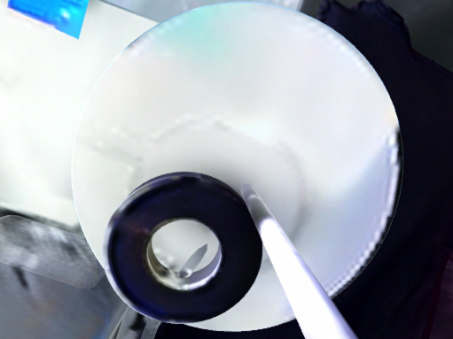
(1) Should the hand be moved left or right to match up with the dark tape roll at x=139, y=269?
Solution: left
(2) In the wrist view, how should the gripper be shifted to sit in line with pixel x=272, y=200, in metres? Round it.
Solution: right by 0.04 metres, up by 0.01 metres
(3) What forward distance along the gripper's axis separates the fingertips from the dark tape roll, in metres? Round it.
Solution: 0.04 metres
(4) What advance is still needed to bring the fingertips level with pixel x=433, y=215, in metres? Round it.
Solution: 0.14 metres
